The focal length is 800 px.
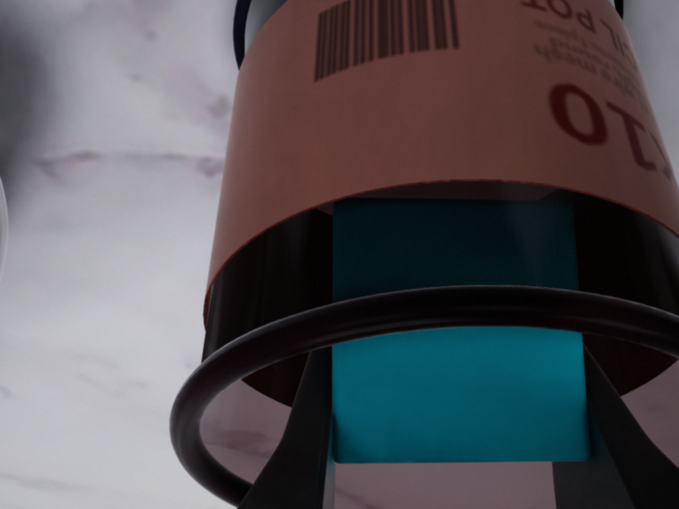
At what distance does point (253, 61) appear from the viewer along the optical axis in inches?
5.72

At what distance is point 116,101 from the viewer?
0.199 meters

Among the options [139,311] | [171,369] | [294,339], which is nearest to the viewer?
[294,339]

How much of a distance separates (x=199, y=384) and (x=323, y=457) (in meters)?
0.021

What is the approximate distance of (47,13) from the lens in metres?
0.178

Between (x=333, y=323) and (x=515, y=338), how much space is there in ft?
0.139

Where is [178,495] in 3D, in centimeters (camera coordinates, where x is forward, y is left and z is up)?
(42.5, 8.5, -12.7)

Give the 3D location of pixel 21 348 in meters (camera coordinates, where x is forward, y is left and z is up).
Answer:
(0.300, 0.119, -0.035)

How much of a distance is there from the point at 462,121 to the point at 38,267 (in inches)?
7.38

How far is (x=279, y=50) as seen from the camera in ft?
0.448

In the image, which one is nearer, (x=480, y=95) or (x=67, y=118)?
(x=480, y=95)

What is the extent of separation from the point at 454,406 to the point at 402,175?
0.125 ft

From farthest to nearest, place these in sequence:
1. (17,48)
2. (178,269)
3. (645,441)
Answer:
(178,269) → (17,48) → (645,441)

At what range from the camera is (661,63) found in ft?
0.619

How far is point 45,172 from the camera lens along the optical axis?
221 mm

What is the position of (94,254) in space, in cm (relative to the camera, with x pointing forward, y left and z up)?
(25.1, 7.7, 0.0)

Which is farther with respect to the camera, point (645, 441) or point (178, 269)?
point (178, 269)

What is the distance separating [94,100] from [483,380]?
0.414 ft

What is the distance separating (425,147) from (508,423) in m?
0.045

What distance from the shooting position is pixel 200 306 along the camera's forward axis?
275 millimetres

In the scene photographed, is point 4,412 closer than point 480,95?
No

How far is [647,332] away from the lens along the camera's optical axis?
0.304 ft

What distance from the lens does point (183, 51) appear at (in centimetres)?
18.6
